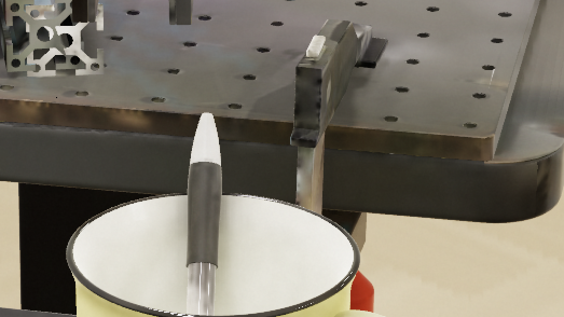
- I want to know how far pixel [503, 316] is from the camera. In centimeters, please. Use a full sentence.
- The depth of pixel [503, 316] is 284 cm.
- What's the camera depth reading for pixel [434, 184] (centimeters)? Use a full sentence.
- From the viewpoint of this photo, pixel [434, 184] is 119 cm away.
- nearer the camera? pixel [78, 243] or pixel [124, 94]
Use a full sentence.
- Comparing pixel [78, 243] and pixel [124, 94], the smaller distance from the camera belongs to pixel [78, 243].
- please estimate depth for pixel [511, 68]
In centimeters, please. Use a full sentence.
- Looking through the camera, pixel [511, 68] is about 124 cm away.
